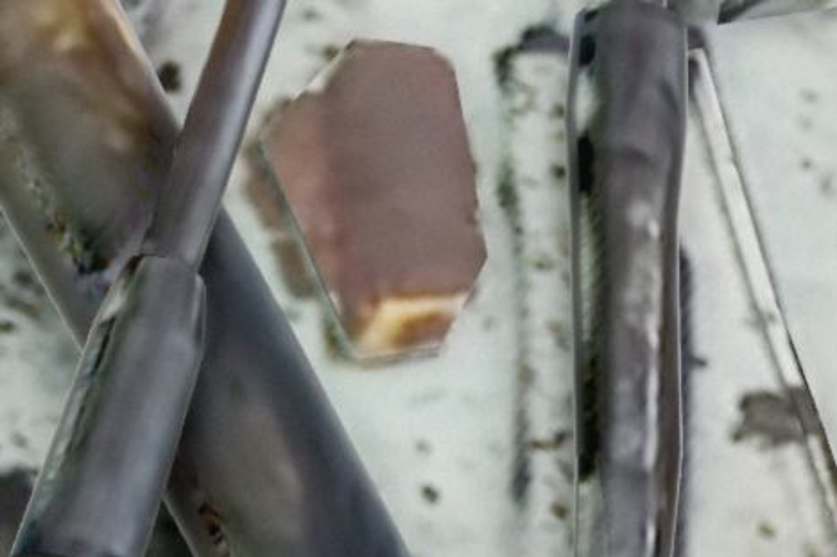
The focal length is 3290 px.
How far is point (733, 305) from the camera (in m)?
0.515
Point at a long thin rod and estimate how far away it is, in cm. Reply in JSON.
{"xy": [809, 423], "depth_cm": 50.6}
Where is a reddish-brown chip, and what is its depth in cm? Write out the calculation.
Pixel: (384, 264)
Opposite edges: (290, 213), (474, 180)
Span in the image = √((474 − 290)² + (213 − 180)²) = 187 px
Real span ≈ 2.9 cm
Distance from the camera = focal length × real span ÷ span in the image = 3290 × 2.9 ÷ 187 = 51.0 cm
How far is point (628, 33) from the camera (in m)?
0.511
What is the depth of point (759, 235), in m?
0.520
